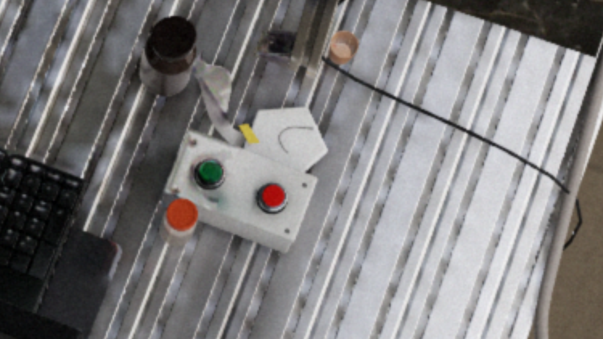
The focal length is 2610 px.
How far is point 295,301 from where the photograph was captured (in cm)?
257.6

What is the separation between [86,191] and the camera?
2578 millimetres

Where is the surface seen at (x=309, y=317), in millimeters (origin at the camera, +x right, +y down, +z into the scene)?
(8, 146, 2574)

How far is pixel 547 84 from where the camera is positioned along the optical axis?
2.680m

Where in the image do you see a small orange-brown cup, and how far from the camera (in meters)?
(343,40), 2.642 meters

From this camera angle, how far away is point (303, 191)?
2540 mm

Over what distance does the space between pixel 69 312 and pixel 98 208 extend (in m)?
0.110

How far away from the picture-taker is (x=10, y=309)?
6.863ft

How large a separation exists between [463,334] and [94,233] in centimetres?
38.2

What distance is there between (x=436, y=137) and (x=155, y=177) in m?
0.289

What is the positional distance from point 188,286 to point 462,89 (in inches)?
13.92

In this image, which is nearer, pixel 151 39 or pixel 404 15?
pixel 151 39

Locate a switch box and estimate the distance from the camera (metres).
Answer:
(243,190), 2.533 metres

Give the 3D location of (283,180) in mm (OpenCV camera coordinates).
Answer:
(-17, 11, 2540)

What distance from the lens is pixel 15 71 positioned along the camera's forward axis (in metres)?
2.599

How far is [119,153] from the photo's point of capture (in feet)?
8.507

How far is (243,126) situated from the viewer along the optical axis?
2.547 meters
